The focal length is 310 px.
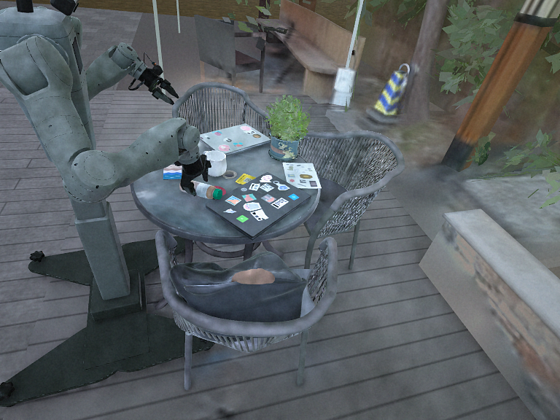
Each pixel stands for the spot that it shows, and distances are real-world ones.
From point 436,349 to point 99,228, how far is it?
67.40 inches

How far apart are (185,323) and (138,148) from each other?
58.8cm

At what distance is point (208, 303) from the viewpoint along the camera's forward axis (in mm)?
800

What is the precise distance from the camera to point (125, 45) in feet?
4.375

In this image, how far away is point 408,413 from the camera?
139.1 centimetres

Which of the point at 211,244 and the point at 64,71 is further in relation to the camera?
the point at 211,244

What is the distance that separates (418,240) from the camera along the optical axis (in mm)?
2288

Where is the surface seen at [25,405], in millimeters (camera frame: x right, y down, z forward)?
(-1013, 777, 1249)

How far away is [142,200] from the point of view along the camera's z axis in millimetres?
1172

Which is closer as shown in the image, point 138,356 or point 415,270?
point 138,356

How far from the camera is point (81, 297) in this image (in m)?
1.635

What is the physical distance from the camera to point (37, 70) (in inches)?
27.40

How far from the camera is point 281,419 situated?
131.4 centimetres

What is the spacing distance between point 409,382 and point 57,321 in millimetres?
1723

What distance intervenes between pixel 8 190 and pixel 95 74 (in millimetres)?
1535

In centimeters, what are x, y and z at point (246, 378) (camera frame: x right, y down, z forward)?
(-15.4, 76.3, 142.4)

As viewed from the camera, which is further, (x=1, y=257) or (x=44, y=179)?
(x=44, y=179)
